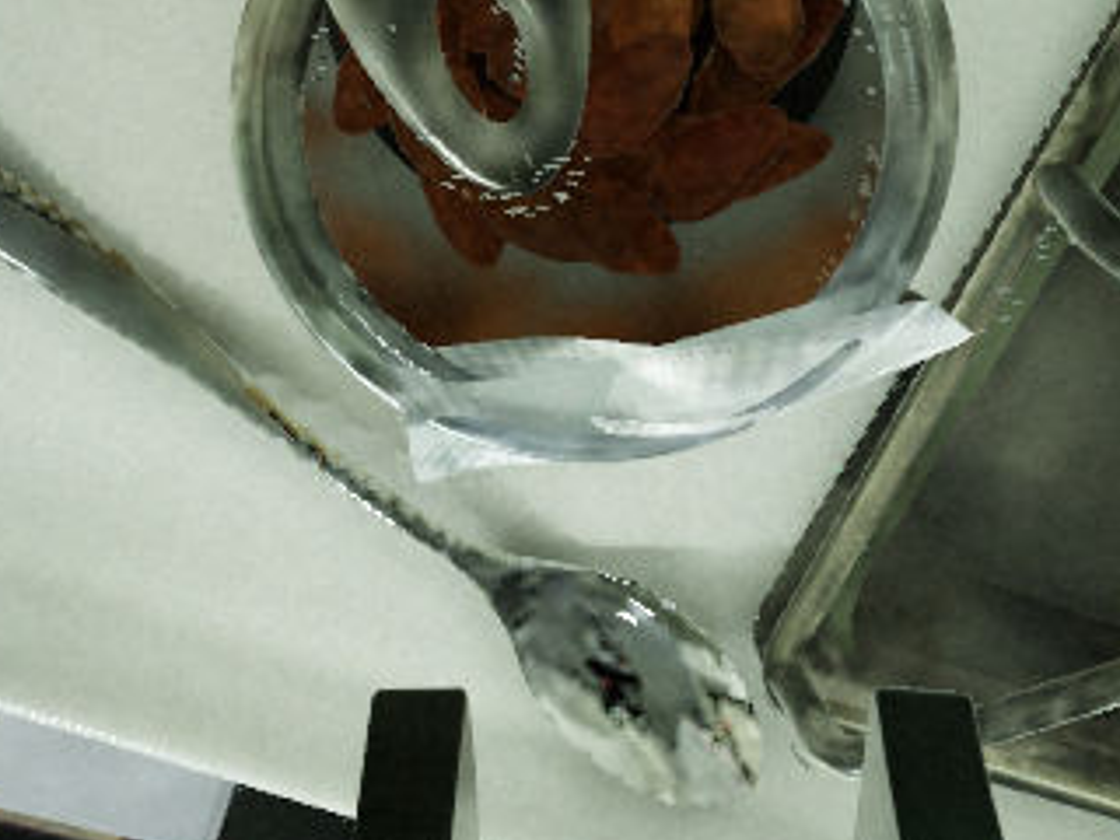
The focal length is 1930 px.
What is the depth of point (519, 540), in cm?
34.0
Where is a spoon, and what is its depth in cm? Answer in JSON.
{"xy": [628, 638], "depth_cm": 35.0}
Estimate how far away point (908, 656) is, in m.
0.365
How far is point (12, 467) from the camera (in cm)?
33.0
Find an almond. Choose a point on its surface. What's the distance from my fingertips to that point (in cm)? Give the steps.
Where the fingertips would meet: at (674, 768), depth ≈ 14.6 cm
Almond: at (621, 120), depth ≈ 25.6 cm
Ahead = object depth − fingertip depth = 25.6 − 14.6 = 11.0 cm
Right of the fingertips ≈ -0.2 cm
Down from the fingertips ≈ -7.5 cm
Total distance = √(ahead² + right² + down²) = √(11.0² + (-0.2)² + (-7.5)²) = 13.3 cm
